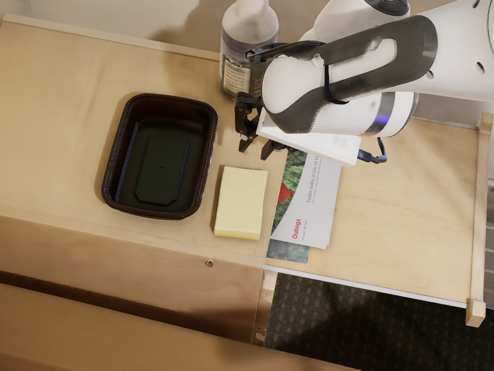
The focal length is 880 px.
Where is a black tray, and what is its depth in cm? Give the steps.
Position in the image: (161, 142)
Opposite edges: (112, 145), (209, 167)
Span in pixels = √((209 − 112)² + (167 − 145)²) = 99 px
Real span ≈ 15.0 cm
Distance from the camera = focal length × real span ÷ span in pixels = 880 × 15.0 ÷ 99 = 133.3 cm
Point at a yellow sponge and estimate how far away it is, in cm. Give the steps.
Position in the image: (246, 183)
Opposite edges: (218, 200), (262, 205)
Span in pixels = √((262 − 218)² + (205 − 200)²) = 44 px
Real span ≈ 6.6 cm
Distance from the camera = focal length × real span ÷ span in pixels = 880 × 6.6 ÷ 44 = 132.0 cm
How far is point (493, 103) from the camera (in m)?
1.57
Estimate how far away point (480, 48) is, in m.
0.78
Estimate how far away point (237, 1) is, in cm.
129.8
